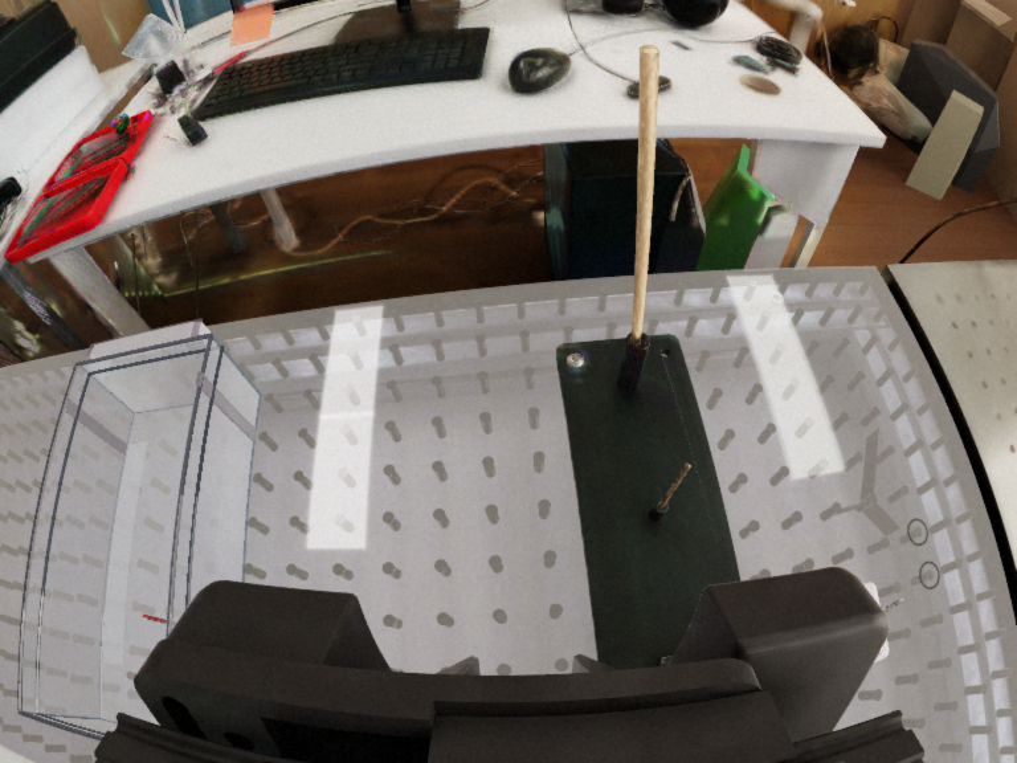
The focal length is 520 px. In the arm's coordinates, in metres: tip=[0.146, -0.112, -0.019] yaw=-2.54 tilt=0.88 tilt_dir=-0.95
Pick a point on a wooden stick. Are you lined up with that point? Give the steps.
Wooden stick: pixel (650, 57)
Where the gripper would land, going straight down: (530, 667)
Gap right in the picture ≈ 0.043 m
Gap up in the picture ≈ 0.143 m
Picture right, in the arm's axes = (cos(yaw), sin(yaw)) = (cos(-2.54), sin(-2.54)) = (-0.824, -0.566)
Picture up, in the arm's axes = (-sin(yaw), cos(yaw)) = (0.566, -0.824)
Move = gap right * picture right + gap up * picture up = 0.043 * (-0.824, -0.566) + 0.143 * (0.566, -0.824) = (0.046, -0.142) m
New position = tip + move = (0.146, -0.112) + (0.046, -0.142) = (0.192, -0.254) m
Length of the move = sqrt(0.046^2 + (-0.142)^2) = 0.149 m
Lined up (within 0.02 m)? 0.149 >= 0.02, so no
